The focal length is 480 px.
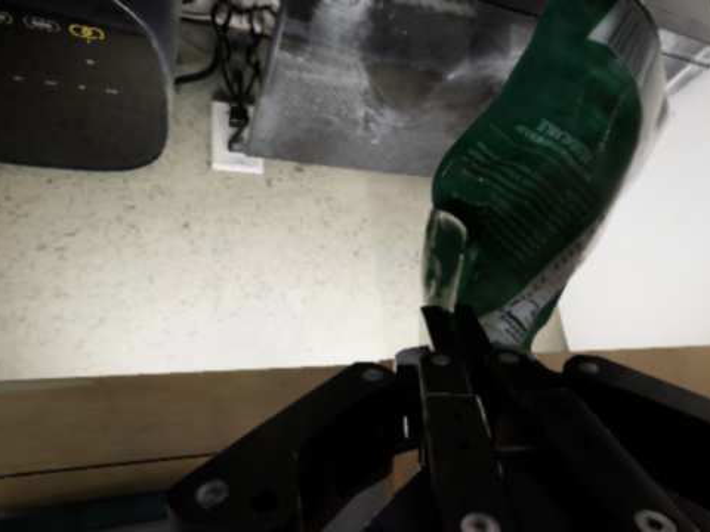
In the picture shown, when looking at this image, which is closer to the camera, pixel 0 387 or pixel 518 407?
pixel 518 407

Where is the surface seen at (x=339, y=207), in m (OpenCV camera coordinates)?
(-0.022, -0.087, 0.709)

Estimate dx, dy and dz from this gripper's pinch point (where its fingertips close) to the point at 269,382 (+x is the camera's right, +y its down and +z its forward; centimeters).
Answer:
(-8.7, 5.3, 14.4)

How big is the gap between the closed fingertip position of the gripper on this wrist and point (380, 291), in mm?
511

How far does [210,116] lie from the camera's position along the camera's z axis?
69.4 cm

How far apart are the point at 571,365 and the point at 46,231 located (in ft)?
2.009

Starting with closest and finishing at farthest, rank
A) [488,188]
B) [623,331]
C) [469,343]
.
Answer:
[469,343] < [488,188] < [623,331]

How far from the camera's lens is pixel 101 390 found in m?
0.282

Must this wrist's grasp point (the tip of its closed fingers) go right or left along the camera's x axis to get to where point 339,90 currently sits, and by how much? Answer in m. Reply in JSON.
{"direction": "left", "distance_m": 0.048}

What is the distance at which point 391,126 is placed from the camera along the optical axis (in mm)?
579

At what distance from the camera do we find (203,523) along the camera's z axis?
7.7 centimetres

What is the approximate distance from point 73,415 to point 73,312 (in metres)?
0.315

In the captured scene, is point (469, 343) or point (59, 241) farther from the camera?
point (59, 241)

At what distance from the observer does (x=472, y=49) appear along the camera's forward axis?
0.473 m

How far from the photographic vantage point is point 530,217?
0.198 meters

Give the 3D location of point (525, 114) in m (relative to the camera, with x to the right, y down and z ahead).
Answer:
(0.066, -0.058, 0.180)

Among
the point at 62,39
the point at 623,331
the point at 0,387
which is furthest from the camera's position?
the point at 623,331

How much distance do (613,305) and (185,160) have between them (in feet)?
2.087

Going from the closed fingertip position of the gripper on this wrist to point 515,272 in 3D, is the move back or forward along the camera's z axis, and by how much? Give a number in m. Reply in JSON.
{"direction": "forward", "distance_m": 0.040}

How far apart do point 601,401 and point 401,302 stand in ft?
1.872

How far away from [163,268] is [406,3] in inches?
15.95

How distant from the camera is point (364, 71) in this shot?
48.8 cm

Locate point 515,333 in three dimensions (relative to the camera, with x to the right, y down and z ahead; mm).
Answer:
(86, 36, 253)

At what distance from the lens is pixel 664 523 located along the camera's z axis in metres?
0.068

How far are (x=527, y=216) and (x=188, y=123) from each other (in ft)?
1.960

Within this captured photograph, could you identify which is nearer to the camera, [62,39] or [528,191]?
[528,191]

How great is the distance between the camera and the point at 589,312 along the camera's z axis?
2.352 ft
